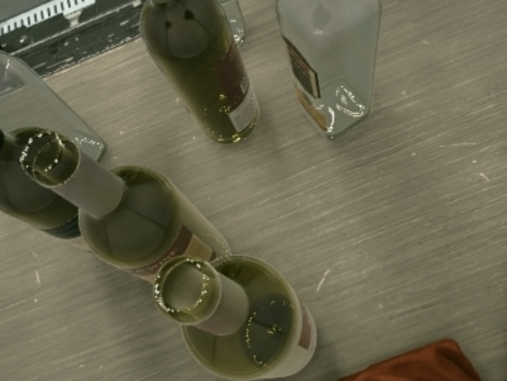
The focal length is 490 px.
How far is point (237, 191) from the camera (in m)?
0.537
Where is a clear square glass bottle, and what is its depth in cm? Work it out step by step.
Location: (329, 79)
Opposite edges: (285, 52), (380, 30)
Span in the image = √((380 − 285)² + (52 − 30)²) = 98 px
True span ≈ 8.4 cm
Distance = focal length × true span / span in the image = 490 × 8.4 / 98 = 42.0 cm
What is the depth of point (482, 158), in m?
0.488
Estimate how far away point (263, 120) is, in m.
0.565
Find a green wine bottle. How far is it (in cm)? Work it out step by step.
Location: (239, 324)
Opposite edges: (188, 349), (284, 278)
Span in the image = √((284 − 188)² + (349 − 278)²) = 119 px
True span ≈ 7.0 cm
Distance = focal length × true span / span in the image = 490 × 7.0 / 119 = 28.8 cm
